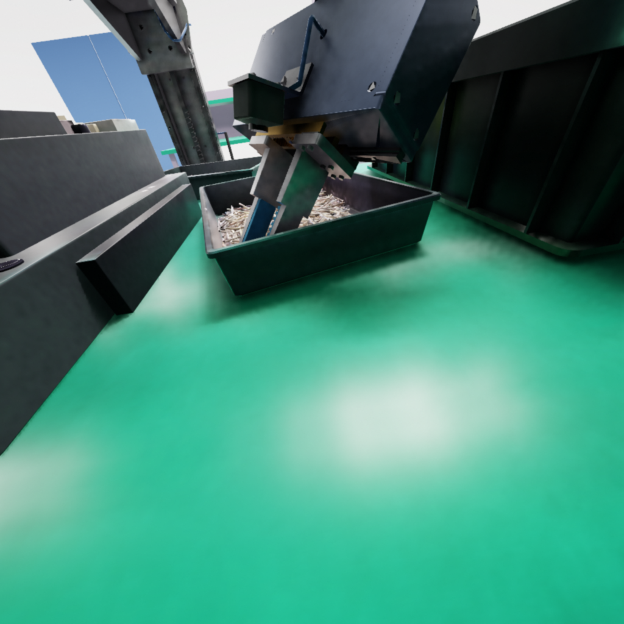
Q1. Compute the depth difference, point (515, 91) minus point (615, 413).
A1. 9.6 centimetres

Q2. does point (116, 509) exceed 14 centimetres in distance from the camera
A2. no

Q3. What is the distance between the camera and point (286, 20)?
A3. 17.9 centimetres

